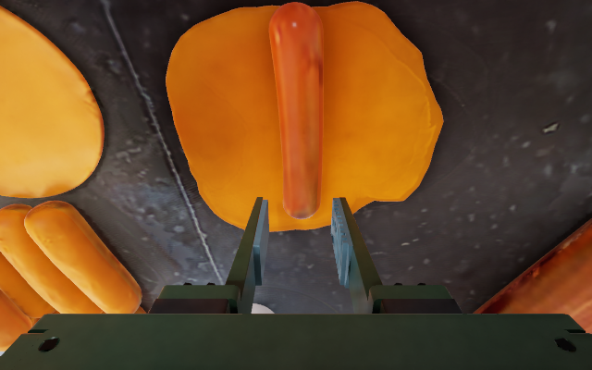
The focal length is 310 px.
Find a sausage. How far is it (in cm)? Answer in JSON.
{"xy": [298, 60], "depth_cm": 13.9}
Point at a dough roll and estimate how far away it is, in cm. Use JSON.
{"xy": [91, 265], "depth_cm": 24.1}
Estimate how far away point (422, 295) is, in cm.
10.1
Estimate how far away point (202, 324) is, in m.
0.09
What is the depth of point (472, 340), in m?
0.08
